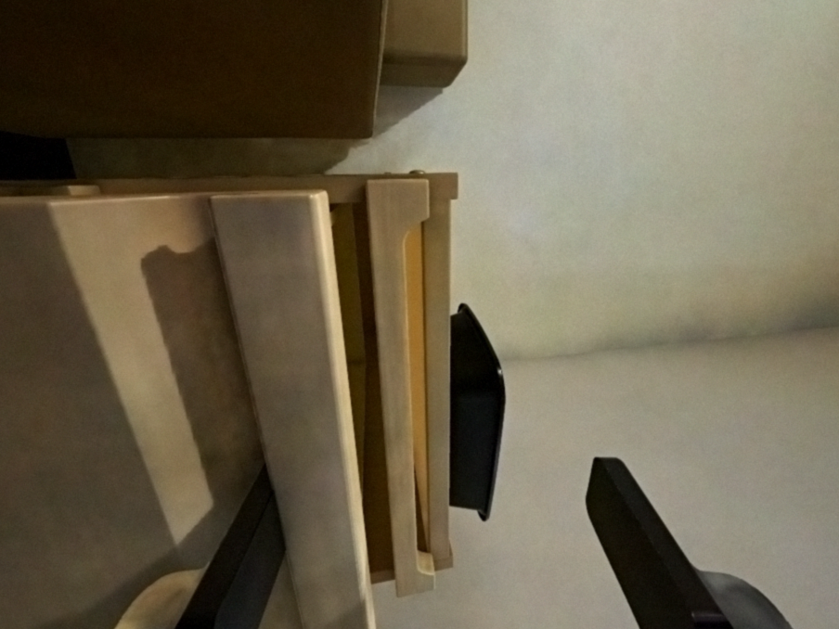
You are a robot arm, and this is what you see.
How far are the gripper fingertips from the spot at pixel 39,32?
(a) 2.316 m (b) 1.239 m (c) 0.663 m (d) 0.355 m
d
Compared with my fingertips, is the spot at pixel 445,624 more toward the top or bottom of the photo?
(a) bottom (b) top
a
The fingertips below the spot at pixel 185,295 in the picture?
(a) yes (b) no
a
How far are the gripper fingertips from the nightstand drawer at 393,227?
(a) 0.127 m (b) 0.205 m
a
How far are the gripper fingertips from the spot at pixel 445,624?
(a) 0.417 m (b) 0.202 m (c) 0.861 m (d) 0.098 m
a
